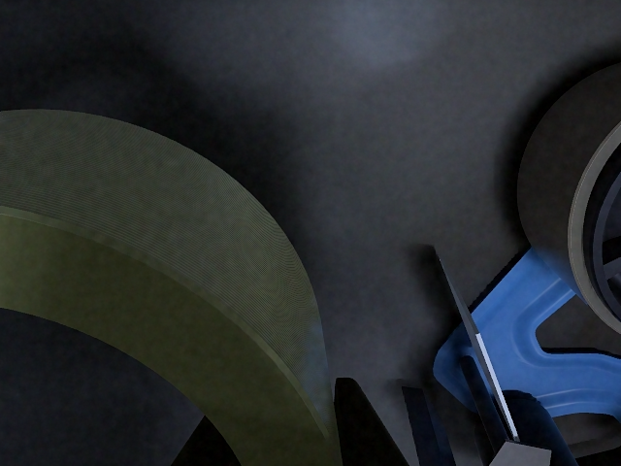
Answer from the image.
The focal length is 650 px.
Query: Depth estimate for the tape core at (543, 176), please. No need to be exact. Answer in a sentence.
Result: The camera is 0.21 m from the tape core at (543, 176).
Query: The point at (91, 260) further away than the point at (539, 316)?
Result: no
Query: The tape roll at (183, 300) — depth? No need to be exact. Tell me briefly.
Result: About 0.07 m from the camera.
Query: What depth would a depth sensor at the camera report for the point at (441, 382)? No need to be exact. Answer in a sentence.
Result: The point at (441, 382) sits about 0.26 m away.
